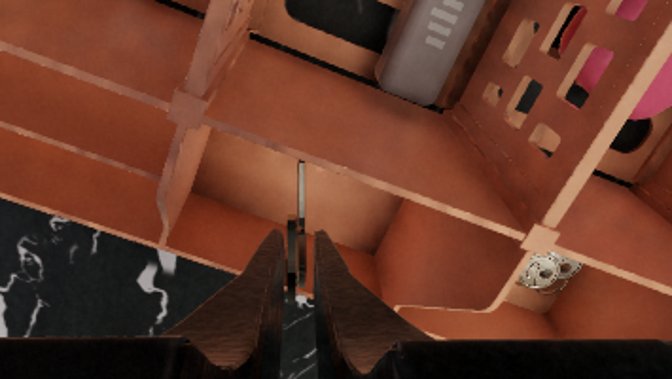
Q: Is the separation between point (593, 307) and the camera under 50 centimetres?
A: yes
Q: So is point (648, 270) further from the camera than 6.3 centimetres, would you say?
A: yes
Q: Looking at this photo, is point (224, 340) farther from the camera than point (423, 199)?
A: no
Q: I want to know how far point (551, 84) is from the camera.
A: ~13.9 centimetres
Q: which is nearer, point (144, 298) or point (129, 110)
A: point (129, 110)
